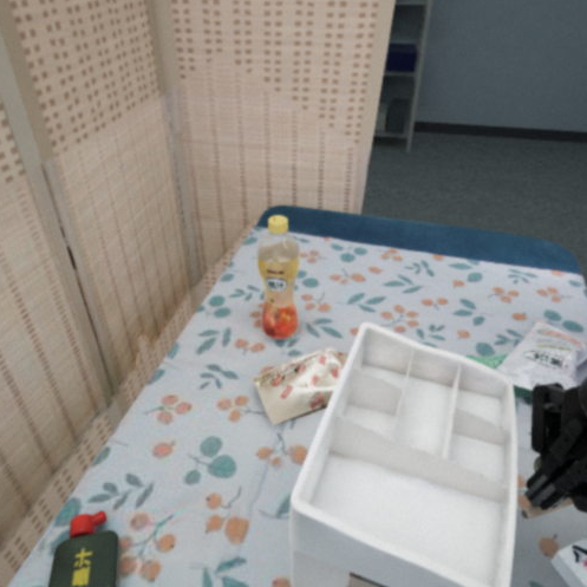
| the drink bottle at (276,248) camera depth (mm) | 740 |
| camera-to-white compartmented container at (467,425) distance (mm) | 441 |
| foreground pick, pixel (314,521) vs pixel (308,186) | pixel (314,521) |
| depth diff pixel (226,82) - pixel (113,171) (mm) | 169 |
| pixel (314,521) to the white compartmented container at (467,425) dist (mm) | 181 |
